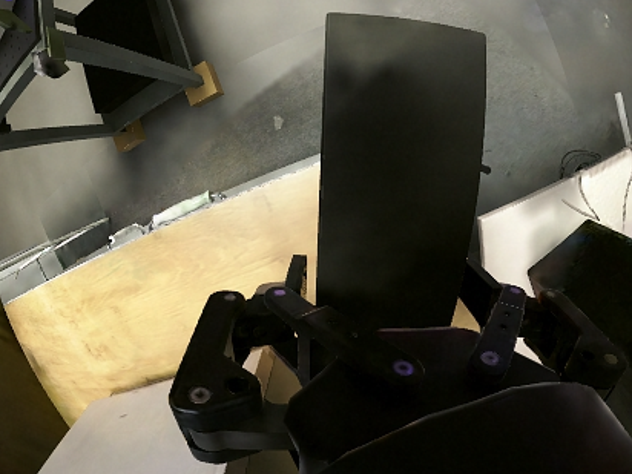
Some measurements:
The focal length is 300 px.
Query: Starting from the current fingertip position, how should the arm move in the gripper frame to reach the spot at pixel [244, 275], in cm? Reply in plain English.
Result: The fingertips will meet the spot at pixel [244, 275] after a gripper-frame move of 11.5 centimetres left, 6.6 centimetres down and 11.5 centimetres forward.
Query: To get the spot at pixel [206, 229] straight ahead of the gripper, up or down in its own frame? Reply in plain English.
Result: To aim directly at the spot at pixel [206, 229], the end effector must shift, in its own frame, down.
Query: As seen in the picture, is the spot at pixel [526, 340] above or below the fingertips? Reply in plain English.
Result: The spot at pixel [526, 340] appears below the fingertips in the picture.
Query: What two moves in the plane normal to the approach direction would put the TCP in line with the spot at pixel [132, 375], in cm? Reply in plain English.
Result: In the plane normal to the approach direction, the tool must move to align with the spot at pixel [132, 375] by 32.9 centimetres left and 26.0 centimetres down.
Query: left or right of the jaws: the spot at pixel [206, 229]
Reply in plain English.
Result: Horizontally, the spot at pixel [206, 229] is offset from the gripper to the left.
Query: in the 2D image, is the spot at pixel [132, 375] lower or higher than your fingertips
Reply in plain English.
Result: The spot at pixel [132, 375] is lower in the 2D image.
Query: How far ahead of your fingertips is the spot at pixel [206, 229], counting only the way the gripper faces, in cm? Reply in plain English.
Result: Projected onto the approach axis, the distance from the fingertips to the spot at pixel [206, 229] comes to 11.6 centimetres.
